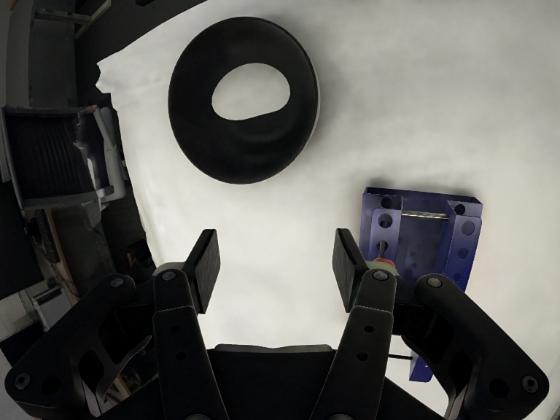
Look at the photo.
### How far are the surface at <188, 173> and the black bowl at <255, 160> from each other? Tell me briefly.
Best guess: 0.105 m.

### need distance the surface at <393, 73> to the surface at <278, 158>
Answer in a sentence.
I'd say 0.153 m.

### What's farther from the viewpoint: the surface at <400, 281> or the black bowl at <255, 160>? Answer in a sentence.
My answer is the black bowl at <255, 160>.

### The surface at <192, 314> is how far from the surface at <400, 281>? Tell me briefly.
roughly 0.071 m

### Estimate the true distance between the surface at <386, 395> and the surface at <354, 249>. Answer in a sentence.
It's about 0.065 m.

### Quick sanity check: the surface at <192, 314> more than 0.03 m out from the camera?
yep

### How far away does the surface at <188, 173> sit from the point where this was shot? Answer in a sentence.
It's about 0.357 m away.

